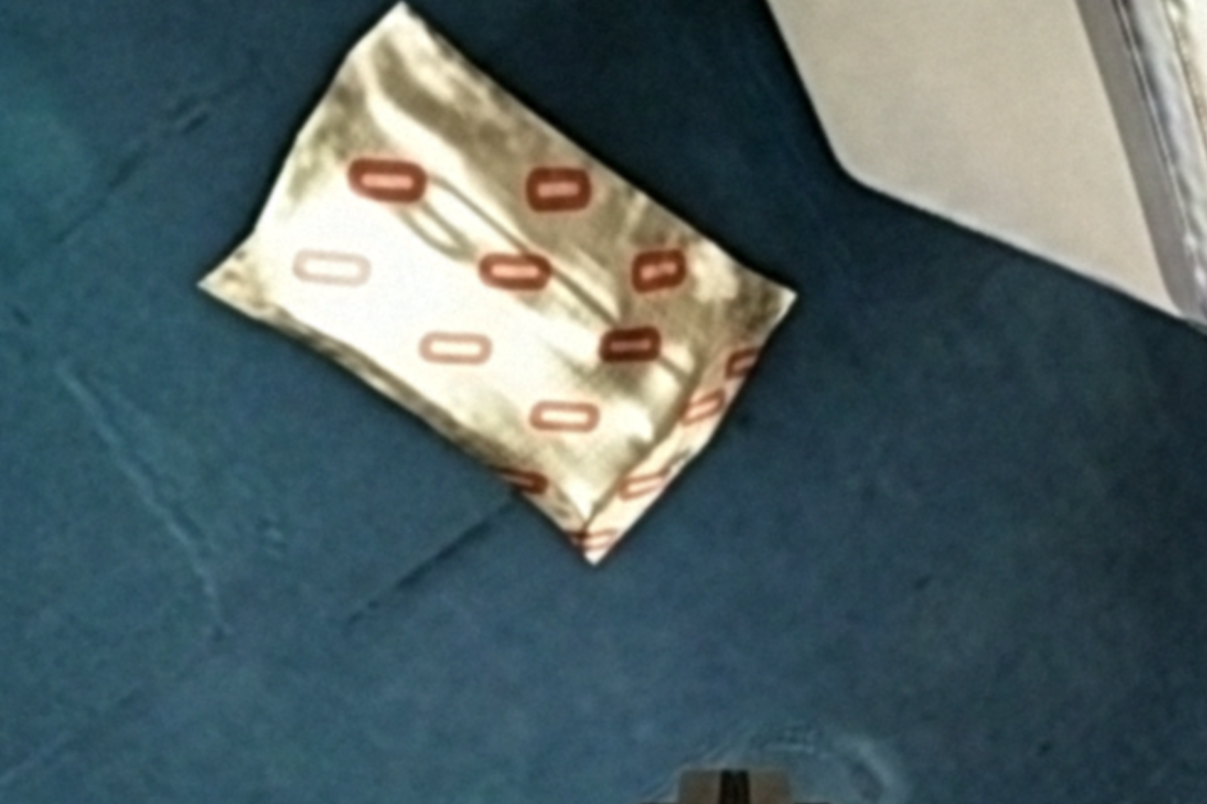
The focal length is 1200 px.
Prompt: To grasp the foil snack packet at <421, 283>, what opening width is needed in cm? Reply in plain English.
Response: Best guess: 8.7 centimetres.

